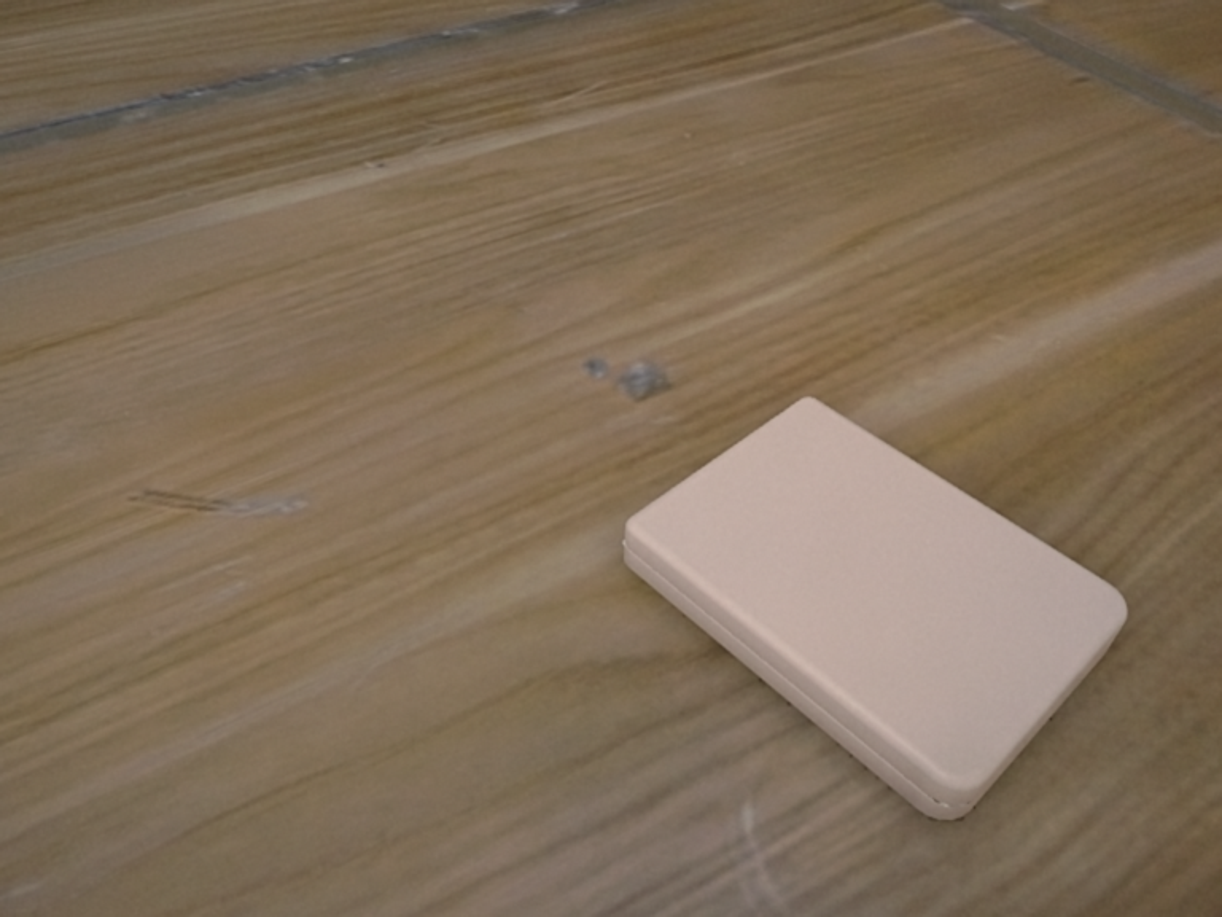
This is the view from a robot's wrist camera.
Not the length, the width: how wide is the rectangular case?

About 3.3 in.

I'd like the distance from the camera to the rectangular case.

About 7.3 in.

